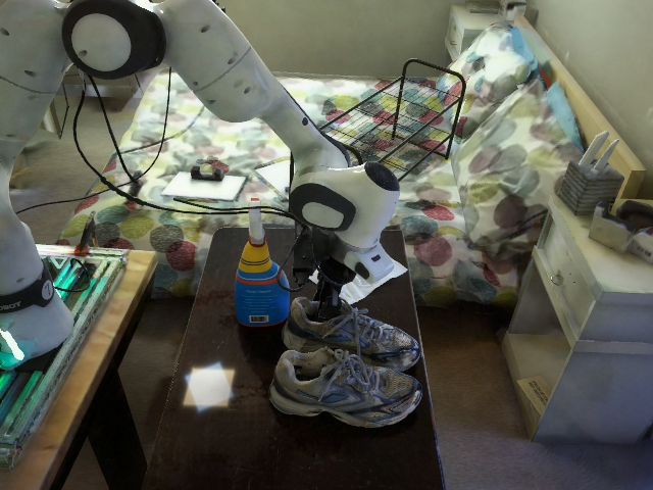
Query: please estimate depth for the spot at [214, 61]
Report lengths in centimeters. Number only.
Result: 76.1
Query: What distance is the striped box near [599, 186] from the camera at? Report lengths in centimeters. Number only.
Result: 164.6
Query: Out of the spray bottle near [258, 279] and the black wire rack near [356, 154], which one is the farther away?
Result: black wire rack
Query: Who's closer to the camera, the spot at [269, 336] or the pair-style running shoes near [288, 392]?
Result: pair-style running shoes near [288, 392]
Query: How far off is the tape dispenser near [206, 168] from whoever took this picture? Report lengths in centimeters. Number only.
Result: 228.3
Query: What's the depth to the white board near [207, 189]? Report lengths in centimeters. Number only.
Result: 225.4
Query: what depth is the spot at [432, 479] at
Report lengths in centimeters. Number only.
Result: 91.3
